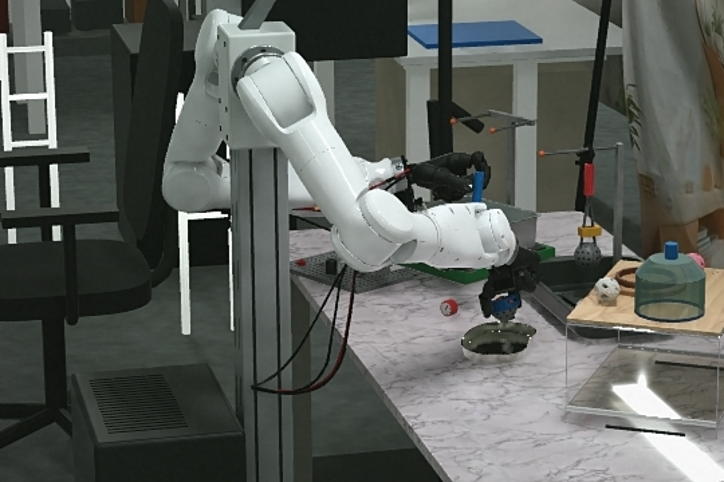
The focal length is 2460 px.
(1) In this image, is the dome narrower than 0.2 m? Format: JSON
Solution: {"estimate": true}
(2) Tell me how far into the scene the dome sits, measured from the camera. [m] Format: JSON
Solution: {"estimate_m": 3.95}
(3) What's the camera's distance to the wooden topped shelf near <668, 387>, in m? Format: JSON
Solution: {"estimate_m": 3.96}
